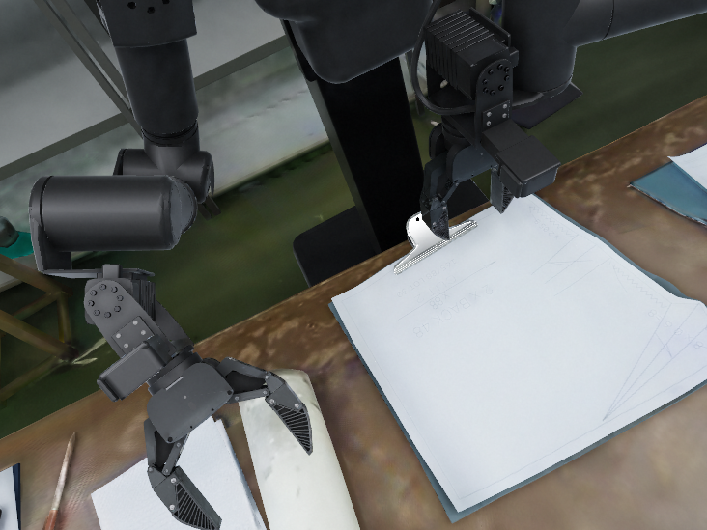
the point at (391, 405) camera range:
27 inches
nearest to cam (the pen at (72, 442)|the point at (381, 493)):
The point at (381, 493)
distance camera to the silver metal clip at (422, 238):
31 inches
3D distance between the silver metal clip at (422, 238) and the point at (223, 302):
49 inches
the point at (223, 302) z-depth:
74 inches
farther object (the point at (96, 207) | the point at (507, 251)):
The point at (507, 251)
